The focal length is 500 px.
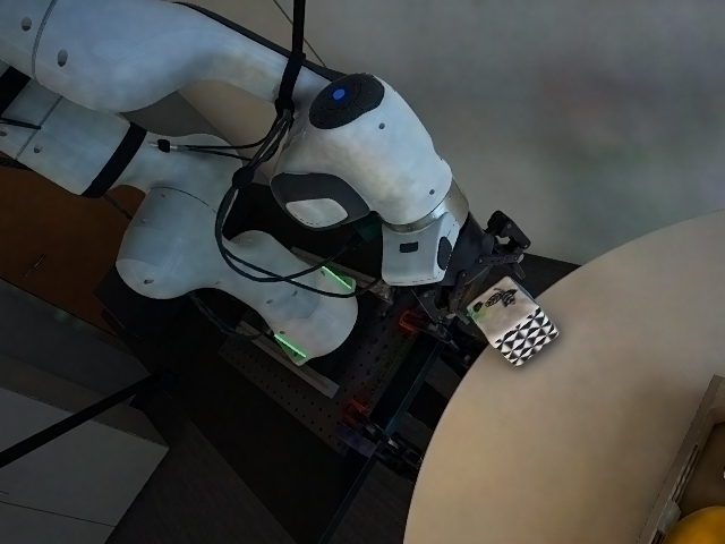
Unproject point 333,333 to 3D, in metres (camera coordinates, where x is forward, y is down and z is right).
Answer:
(0.858, 0.106, -0.049)

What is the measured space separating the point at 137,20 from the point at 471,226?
367 mm

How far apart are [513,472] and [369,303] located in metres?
0.376

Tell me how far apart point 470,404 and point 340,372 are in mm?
263

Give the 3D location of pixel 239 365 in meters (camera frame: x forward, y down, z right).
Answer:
(1.063, 0.198, -0.261)

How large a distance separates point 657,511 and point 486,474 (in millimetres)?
208

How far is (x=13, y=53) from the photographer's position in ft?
1.357

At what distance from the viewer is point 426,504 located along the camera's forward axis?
0.674m

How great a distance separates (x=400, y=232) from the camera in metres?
0.509

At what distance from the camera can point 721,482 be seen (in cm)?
51.1

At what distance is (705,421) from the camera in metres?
0.508

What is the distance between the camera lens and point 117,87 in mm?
436

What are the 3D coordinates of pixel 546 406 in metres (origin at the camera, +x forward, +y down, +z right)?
(0.654, 0.175, 0.240)

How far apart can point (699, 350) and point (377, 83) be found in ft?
1.600

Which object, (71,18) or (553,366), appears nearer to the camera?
(71,18)

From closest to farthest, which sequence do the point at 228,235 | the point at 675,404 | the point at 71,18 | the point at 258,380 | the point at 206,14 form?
the point at 71,18, the point at 206,14, the point at 675,404, the point at 258,380, the point at 228,235

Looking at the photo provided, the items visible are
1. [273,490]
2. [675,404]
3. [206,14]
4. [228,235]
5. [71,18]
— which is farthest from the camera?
[228,235]

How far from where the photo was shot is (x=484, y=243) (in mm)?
581

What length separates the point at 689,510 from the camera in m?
0.513

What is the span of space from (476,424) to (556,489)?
13.1 cm

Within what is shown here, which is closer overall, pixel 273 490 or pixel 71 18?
pixel 71 18

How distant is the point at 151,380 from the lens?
1137mm

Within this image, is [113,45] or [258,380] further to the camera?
[258,380]
